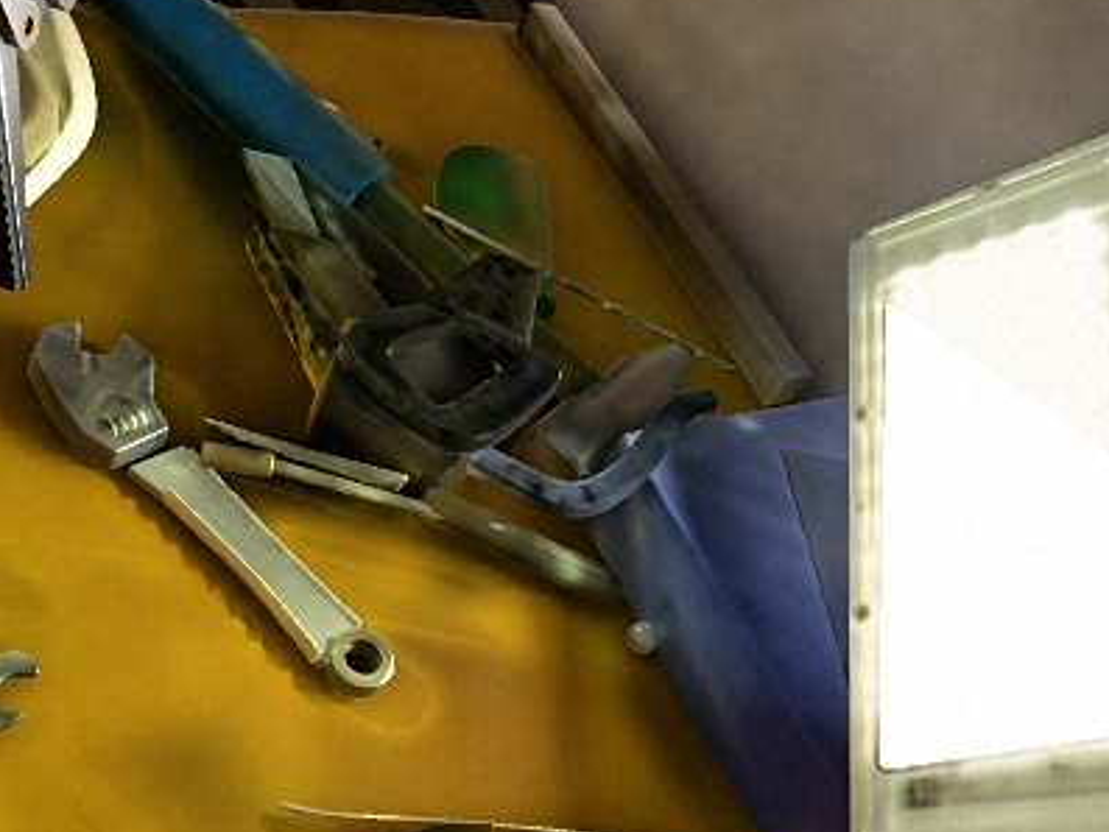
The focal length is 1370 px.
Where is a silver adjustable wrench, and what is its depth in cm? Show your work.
Location: (294, 604)
Edges: (154, 458), (382, 686)
Apparent span = √((382 - 154)² + (686 - 458)²) = 322 px
True span ≈ 10.2 cm
Depth = focal length × true span / apparent span = 1370 × 10.2 / 322 = 43.4 cm
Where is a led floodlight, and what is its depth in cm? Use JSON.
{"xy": [1096, 691], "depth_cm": 36.5}
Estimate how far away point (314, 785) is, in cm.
38.8
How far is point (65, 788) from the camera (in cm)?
35.8
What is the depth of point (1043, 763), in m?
0.37
